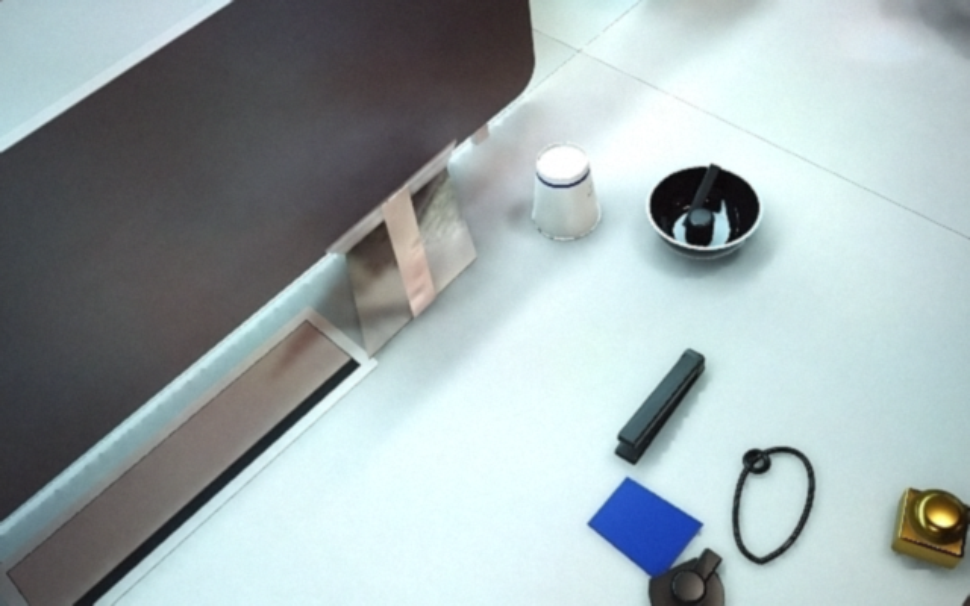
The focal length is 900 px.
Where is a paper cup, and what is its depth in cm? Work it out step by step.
Position in the image: (566, 212)
Opposite edges: (566, 142), (566, 240)
Span in pixels = 240 - 142 = 98 px
Physical span ≈ 10.7 cm
Distance from the camera = focal length × physical span / span in pixels = 900 × 10.7 / 98 = 98.3 cm
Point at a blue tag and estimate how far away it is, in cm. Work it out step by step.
Position in the image: (640, 524)
Opposite edges: (611, 496), (680, 553)
Span in pixels = √((680 - 611)² + (553 - 496)²) = 89 px
Physical span ≈ 7.7 cm
Distance from the camera = focal length × physical span / span in pixels = 900 × 7.7 / 89 = 77.9 cm
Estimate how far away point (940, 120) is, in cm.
103.1
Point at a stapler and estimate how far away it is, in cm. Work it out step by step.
Position in the image: (679, 373)
Opposite edges: (621, 457), (697, 352)
Span in pixels = √((697 - 621)² + (457 - 352)²) = 130 px
Physical span ≈ 12.8 cm
Distance from the camera = focal length × physical span / span in pixels = 900 × 12.8 / 130 = 88.6 cm
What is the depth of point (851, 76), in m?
1.091
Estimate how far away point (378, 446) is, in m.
0.873
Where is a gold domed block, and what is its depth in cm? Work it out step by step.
Position in the image: (937, 524)
Opposite edges: (925, 561), (938, 489)
Span in pixels = √((938 - 925)² + (561 - 489)²) = 73 px
Physical span ≈ 6.2 cm
Distance from the camera = focal length × physical span / span in pixels = 900 × 6.2 / 73 = 76.4 cm
